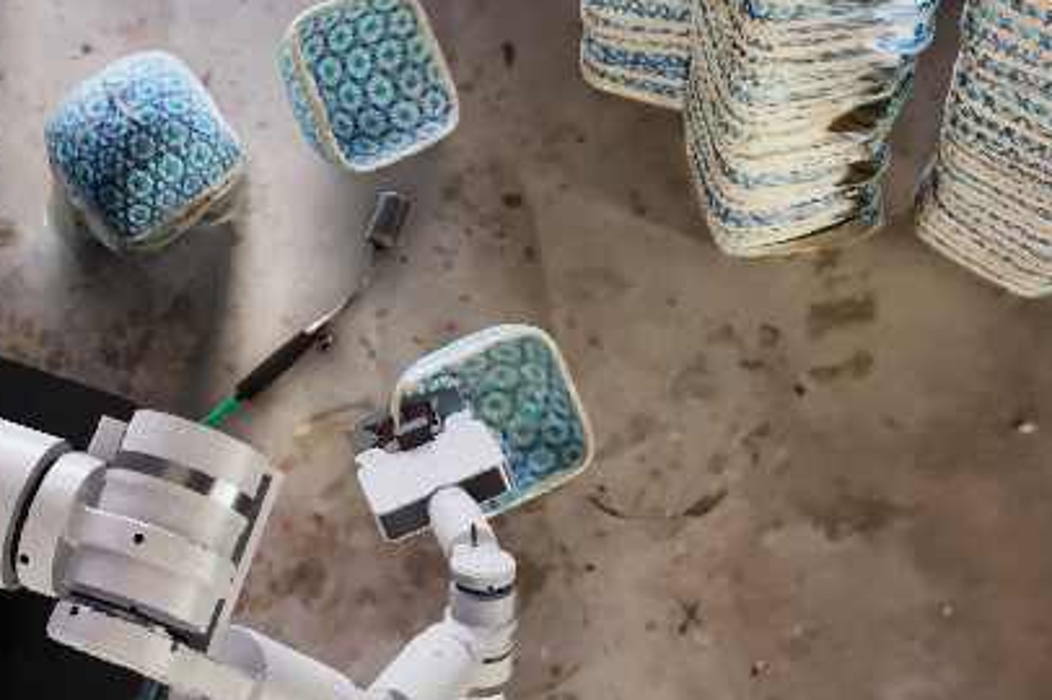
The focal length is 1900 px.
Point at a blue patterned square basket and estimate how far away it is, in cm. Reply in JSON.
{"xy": [382, 42], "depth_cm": 255.1}
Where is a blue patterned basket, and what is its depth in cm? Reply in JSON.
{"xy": [190, 141], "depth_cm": 239.6}
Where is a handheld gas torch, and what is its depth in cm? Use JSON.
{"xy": [389, 237], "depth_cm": 246.7}
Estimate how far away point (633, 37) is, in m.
2.453
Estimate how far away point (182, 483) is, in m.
1.331
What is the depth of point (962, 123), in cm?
208.8
